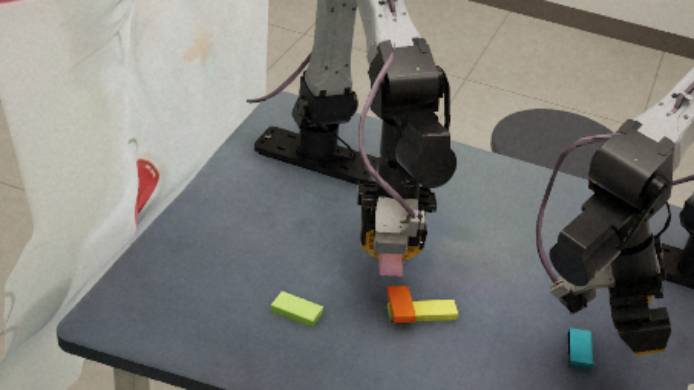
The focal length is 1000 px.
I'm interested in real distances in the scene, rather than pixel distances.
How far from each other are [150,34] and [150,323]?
0.417 m

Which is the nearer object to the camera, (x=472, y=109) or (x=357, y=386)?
(x=357, y=386)

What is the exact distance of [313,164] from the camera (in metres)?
1.593

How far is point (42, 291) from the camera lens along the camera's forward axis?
50.96 inches

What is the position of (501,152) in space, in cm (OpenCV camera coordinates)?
(34.4, -9.5, 220.3)

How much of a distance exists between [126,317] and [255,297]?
0.560 ft

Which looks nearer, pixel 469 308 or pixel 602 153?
pixel 602 153

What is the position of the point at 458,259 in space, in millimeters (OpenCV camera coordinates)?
(164, 95, 1459)

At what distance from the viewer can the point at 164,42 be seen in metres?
1.462

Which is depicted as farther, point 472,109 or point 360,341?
point 472,109

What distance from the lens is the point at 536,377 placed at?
4.203 feet

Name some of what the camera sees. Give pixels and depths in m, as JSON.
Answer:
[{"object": "light green block", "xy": [293, 308], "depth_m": 1.330}, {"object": "orange block", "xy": [405, 303], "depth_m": 1.337}, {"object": "teal block", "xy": [584, 354], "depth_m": 1.305}, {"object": "yellow long block", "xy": [443, 308], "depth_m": 1.354}]

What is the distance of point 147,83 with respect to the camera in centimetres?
146.2

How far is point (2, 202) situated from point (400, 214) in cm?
169.5

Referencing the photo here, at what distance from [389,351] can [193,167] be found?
0.497m

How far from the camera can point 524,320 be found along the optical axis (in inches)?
53.75

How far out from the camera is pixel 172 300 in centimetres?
134.1

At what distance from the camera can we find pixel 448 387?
4.114 feet
